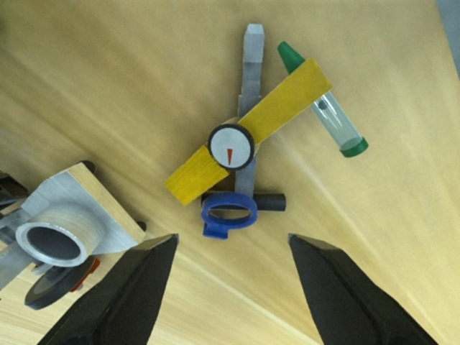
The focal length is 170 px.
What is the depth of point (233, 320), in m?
0.231
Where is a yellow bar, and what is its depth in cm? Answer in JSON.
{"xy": [314, 88], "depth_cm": 6.6}
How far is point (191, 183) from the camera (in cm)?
10.2
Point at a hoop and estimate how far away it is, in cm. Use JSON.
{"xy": [215, 225], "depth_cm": 12.8}
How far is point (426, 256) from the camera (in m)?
0.164
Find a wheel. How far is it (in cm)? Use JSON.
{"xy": [51, 288], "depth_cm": 13.0}
